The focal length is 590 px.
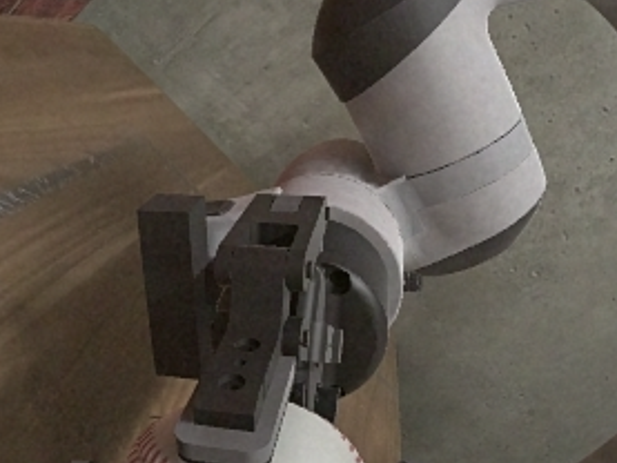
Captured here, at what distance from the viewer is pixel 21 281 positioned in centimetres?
37.5

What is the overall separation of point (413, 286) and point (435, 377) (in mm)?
800

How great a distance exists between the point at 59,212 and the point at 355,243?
31.2 centimetres

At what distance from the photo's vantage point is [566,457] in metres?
1.056

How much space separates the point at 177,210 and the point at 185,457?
5.98 inches

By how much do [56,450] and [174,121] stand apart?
64.3 centimetres

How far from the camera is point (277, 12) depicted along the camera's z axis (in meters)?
0.888

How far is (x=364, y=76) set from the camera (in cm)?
30.5

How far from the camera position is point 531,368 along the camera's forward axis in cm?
101.1

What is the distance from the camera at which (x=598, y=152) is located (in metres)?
0.894

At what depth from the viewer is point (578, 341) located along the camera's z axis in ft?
3.239

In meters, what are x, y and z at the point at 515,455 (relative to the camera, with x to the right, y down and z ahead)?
(0.414, 0.435, 1.065)

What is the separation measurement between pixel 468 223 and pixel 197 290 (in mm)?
152

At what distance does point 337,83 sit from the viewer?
0.323 meters

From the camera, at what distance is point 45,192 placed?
0.472 metres

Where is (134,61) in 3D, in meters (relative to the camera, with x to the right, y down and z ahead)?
(-0.286, -0.286, 0.931)

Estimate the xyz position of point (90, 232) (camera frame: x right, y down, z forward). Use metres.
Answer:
(-0.188, 0.001, 0.487)

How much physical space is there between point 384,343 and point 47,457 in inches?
7.86
